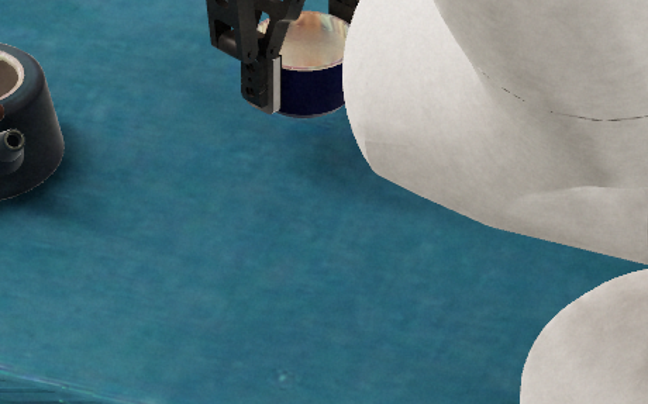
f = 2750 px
Measured from the camera, the spot at pixel (602, 52) is 72 cm away.
The spot at pixel (644, 280) appears at a camera distance of 104 cm.
The spot at pixel (557, 135) has a depth from the camera of 81 cm.
The depth at the spot at pixel (631, 89) is 75 cm.
